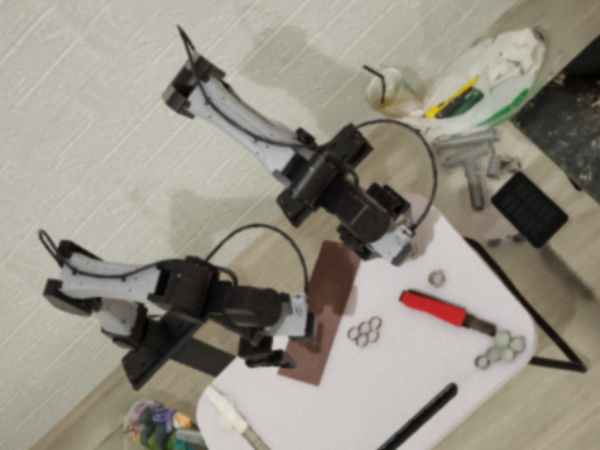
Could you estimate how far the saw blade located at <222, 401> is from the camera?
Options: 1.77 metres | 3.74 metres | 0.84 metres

1.77 metres

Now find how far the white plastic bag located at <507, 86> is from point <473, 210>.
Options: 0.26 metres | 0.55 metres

0.26 metres

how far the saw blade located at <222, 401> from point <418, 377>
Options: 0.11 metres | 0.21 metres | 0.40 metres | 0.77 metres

0.40 metres

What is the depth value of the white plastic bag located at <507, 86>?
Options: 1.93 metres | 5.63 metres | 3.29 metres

1.93 metres

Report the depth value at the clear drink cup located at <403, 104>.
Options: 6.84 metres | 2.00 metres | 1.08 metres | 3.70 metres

2.00 metres

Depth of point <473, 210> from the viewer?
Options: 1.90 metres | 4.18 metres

1.90 metres

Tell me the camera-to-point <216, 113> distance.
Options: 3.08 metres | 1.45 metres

1.45 metres

